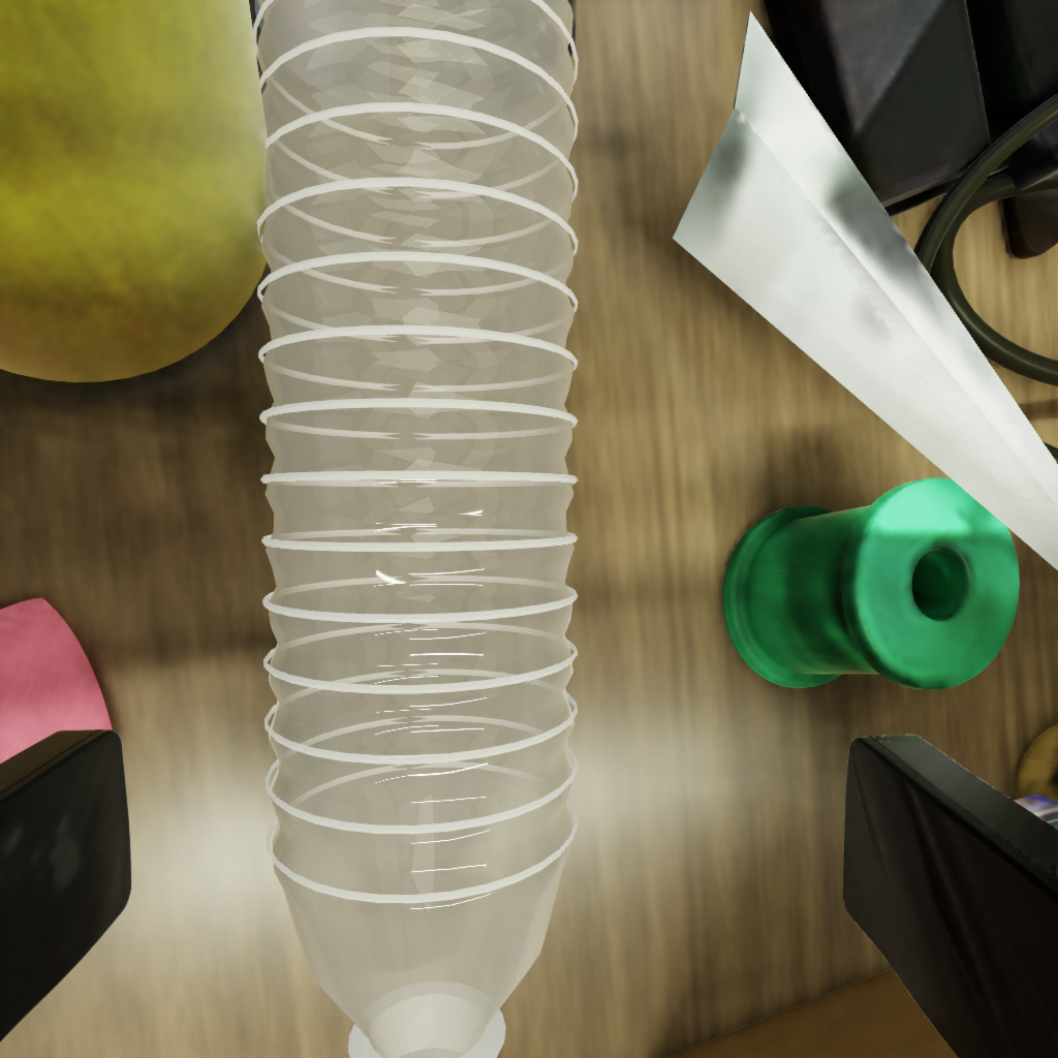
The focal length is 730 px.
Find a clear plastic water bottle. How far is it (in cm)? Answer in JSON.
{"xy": [380, 332], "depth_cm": 11.4}
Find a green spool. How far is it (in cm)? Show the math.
Pixel: (919, 577)
Edge pixels: (853, 508), (890, 680)
Size in the image = √((890 - 853)² + (680 - 508)²) = 176 px
Physical size ≈ 4.2 cm
Distance from the camera = focal length · physical size / size in the image = 730 · 4.2 / 176 = 17.4 cm
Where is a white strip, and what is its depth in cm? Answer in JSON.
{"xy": [827, 251], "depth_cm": 14.9}
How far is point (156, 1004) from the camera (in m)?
0.164
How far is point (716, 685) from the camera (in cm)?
19.9
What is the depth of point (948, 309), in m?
0.149
